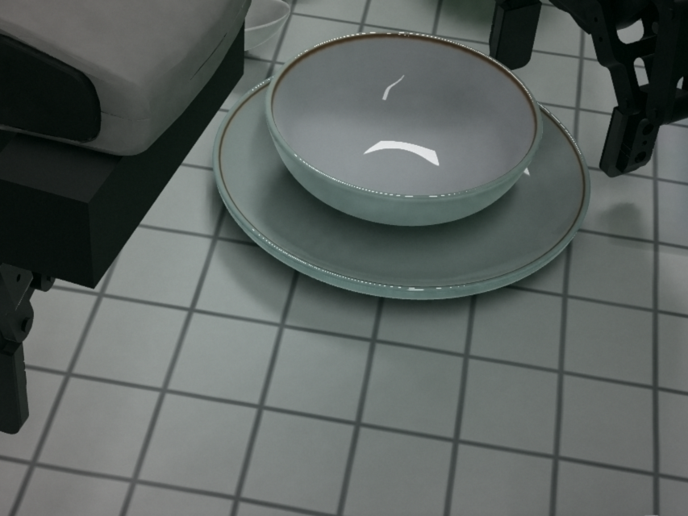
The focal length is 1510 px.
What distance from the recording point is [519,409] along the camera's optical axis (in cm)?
61.1

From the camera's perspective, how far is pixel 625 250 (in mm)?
690

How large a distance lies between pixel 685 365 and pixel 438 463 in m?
0.12

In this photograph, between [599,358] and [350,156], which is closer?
[599,358]

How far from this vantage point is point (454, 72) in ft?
2.37

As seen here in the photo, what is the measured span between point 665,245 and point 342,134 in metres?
0.16

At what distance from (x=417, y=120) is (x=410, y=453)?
7.70 inches

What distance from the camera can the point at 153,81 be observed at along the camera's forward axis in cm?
31.6

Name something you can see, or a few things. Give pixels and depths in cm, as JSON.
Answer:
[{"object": "light blue white bowl", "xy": [404, 142], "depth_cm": 71.6}]

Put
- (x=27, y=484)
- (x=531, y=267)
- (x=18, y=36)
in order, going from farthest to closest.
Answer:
(x=531, y=267), (x=27, y=484), (x=18, y=36)

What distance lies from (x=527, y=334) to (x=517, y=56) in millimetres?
179

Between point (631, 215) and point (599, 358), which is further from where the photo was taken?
point (631, 215)

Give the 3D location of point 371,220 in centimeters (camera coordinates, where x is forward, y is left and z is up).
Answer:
(65.4, -1.2, 1.6)

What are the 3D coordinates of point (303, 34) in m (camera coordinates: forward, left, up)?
(0.800, 0.021, 0.119)

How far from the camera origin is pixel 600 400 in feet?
2.03

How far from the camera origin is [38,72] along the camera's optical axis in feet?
1.04

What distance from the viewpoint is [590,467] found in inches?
23.28

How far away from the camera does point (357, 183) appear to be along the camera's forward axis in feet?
2.26
